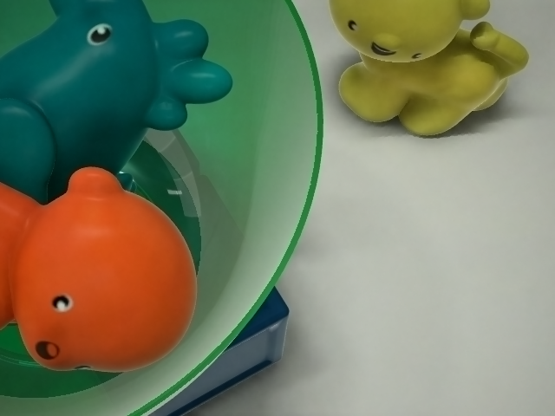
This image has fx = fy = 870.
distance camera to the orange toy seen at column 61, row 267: 19.7cm
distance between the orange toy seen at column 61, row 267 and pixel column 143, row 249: 1.9cm
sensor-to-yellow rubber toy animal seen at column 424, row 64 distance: 31.6cm
